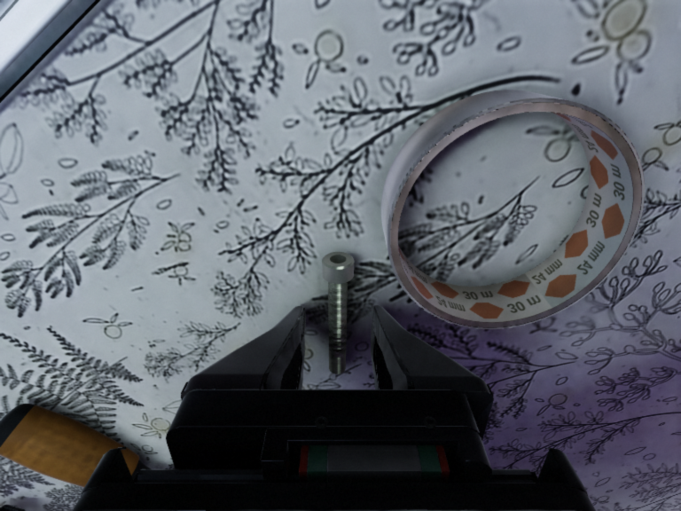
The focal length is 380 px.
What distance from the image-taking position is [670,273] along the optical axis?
0.165 m

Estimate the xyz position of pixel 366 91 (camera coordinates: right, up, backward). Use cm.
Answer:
(0.9, 5.7, -13.2)

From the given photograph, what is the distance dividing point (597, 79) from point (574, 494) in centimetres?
12.7

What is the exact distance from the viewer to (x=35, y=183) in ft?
0.490

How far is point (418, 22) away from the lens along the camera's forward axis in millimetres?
122

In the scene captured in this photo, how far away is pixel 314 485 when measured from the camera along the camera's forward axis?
7.4 centimetres

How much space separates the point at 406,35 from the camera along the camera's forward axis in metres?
0.124

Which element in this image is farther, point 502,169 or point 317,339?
point 317,339

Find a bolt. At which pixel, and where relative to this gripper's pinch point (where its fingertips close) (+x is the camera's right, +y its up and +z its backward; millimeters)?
[335, 261], offset (-1, 27, 14)

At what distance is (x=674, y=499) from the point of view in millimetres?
245

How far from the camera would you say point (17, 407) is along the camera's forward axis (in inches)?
7.72

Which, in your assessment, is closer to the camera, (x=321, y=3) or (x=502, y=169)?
(x=321, y=3)

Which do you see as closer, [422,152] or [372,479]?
[372,479]

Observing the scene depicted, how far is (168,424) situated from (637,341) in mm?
247

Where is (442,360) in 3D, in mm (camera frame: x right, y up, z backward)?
(29, -30, -109)

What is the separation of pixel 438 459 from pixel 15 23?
6.90 inches

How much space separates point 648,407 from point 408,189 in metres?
0.195

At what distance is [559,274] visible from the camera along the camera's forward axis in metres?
0.151
